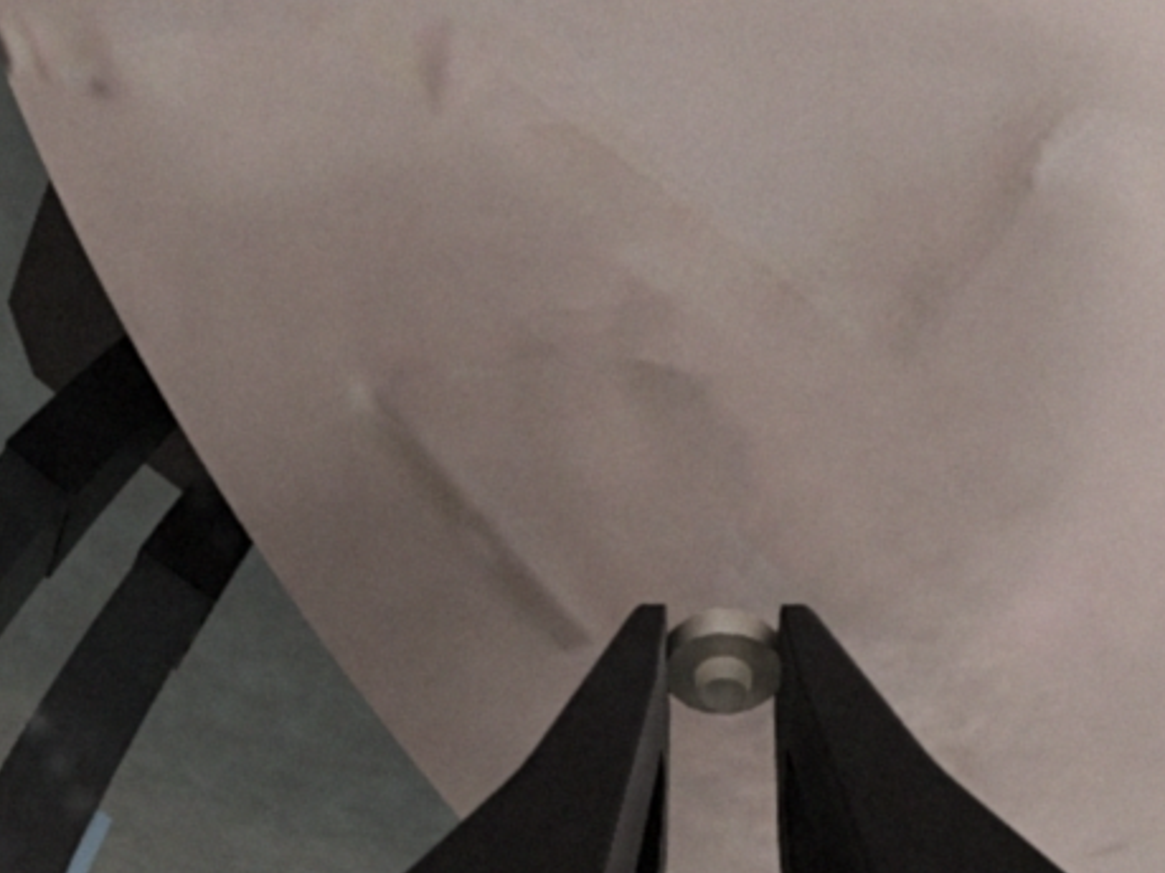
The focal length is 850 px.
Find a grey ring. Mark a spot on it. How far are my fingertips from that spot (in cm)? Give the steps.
Where the fingertips would meet: pixel (722, 647), depth ≈ 9.1 cm
Grey ring: pixel (742, 653), depth ≈ 8.3 cm
Ahead = object depth − fingertip depth = 8.3 − 9.1 = -0.8 cm
Right of the fingertips ≈ 0.2 cm
Down from the fingertips ≈ 0.0 cm
Total distance = √(ahead² + right² + down²) = √((-0.8)² + 0.2² + 0.0²) = 0.8 cm
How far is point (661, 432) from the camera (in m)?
0.151
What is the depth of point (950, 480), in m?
0.156
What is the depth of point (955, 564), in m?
0.169
